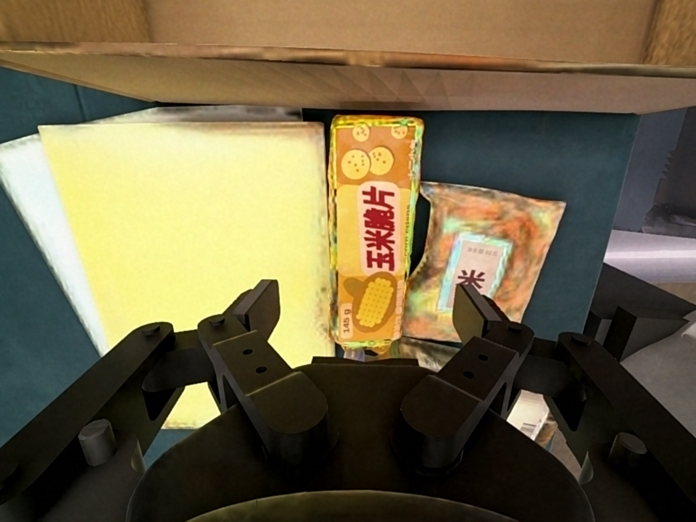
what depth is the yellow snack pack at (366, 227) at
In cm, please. About 21.0 cm.
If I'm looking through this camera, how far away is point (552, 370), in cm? About 9.3 cm.
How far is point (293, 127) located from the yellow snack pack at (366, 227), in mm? About 95 mm.
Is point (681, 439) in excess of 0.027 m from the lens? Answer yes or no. Yes.
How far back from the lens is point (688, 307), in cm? About 30.2 cm.
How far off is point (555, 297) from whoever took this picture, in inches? About 10.4 in.
